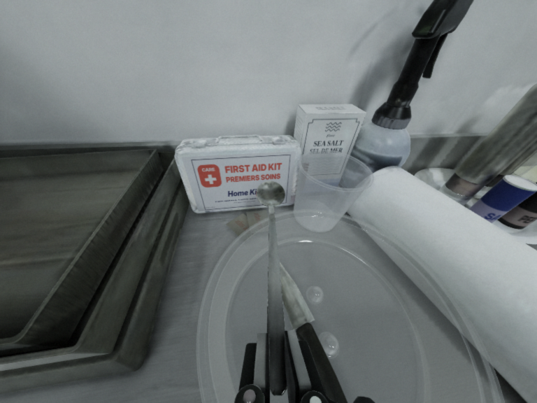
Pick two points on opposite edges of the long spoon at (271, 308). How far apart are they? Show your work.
Physical span ≈ 19.8 cm
Edges: (270, 181), (272, 394)
Span in the image = √((272 − 270)² + (394 − 181)²) = 213 px
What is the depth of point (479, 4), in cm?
26.2
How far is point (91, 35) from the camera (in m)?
0.233
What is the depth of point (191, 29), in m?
0.241
